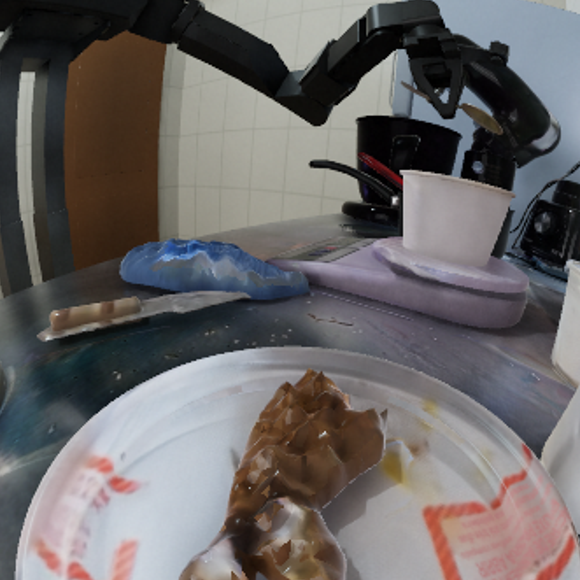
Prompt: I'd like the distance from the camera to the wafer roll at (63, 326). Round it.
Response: 16 cm.

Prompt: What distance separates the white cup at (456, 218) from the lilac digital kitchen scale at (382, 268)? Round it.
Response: 7 cm.

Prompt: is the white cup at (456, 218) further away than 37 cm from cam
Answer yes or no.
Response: No.

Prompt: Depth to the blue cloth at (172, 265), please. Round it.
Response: 23 cm.

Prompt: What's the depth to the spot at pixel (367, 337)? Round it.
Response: 19 cm.

